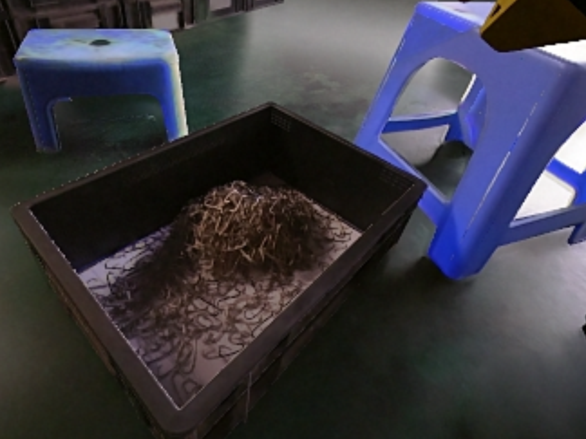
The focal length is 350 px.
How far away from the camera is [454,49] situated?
0.388 meters

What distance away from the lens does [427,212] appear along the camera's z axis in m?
0.464

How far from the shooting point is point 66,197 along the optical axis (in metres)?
0.311

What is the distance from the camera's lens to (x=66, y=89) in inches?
18.17

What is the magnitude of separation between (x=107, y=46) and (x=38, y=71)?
0.337ft

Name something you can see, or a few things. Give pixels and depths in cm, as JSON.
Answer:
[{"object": "white sheet", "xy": [187, 336], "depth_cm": 34.3}, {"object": "dark grey bin", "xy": [98, 212], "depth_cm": 34.7}, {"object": "blue low stool", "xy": [46, 60], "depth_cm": 43.2}]

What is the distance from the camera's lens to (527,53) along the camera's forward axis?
324 millimetres

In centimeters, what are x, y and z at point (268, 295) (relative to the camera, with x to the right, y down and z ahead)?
(-3.2, 7.8, 38.9)

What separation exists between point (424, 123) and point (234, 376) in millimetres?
545

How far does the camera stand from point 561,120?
338mm

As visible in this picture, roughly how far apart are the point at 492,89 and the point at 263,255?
0.954ft

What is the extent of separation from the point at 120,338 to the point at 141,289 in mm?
147

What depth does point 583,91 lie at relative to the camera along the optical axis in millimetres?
322

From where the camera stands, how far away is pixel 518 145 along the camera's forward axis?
35.0cm

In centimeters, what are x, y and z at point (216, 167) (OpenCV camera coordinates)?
(-10.7, -7.1, 45.2)

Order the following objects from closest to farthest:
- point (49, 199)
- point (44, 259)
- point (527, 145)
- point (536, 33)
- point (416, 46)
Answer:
point (536, 33) < point (44, 259) < point (49, 199) < point (527, 145) < point (416, 46)

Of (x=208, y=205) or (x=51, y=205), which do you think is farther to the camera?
(x=208, y=205)

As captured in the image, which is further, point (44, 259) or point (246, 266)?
point (246, 266)
